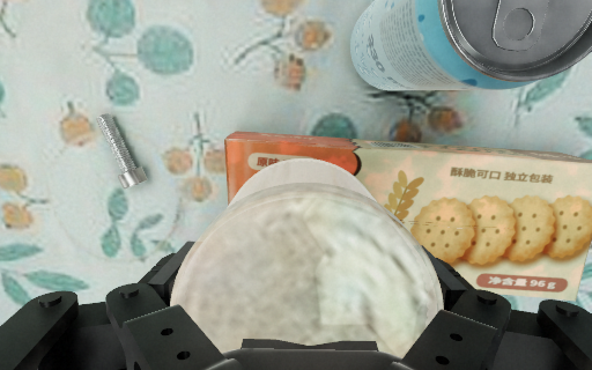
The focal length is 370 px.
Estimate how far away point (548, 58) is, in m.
0.108
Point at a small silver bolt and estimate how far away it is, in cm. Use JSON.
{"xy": [133, 176], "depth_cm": 24.4}
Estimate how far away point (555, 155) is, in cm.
24.1
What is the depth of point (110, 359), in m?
0.098
